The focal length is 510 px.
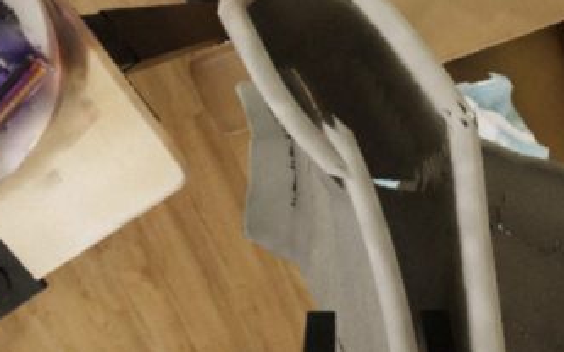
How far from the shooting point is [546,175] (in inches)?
9.30

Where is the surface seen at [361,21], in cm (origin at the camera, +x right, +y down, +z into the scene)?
(1.9, -3.6, 11.2)

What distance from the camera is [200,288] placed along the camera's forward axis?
5.093 ft

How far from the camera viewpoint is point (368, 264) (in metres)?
0.160

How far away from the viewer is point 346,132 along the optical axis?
0.286 ft

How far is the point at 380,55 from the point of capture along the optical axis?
0.407 ft

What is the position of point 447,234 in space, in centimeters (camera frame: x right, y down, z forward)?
(4.1, 1.3, 12.0)

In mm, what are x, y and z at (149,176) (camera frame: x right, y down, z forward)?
(-128, -4, 544)

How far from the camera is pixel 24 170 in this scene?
1.855ft

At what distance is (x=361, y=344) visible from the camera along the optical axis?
193 mm

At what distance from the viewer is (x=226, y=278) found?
1.526 m

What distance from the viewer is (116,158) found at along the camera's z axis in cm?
54.3
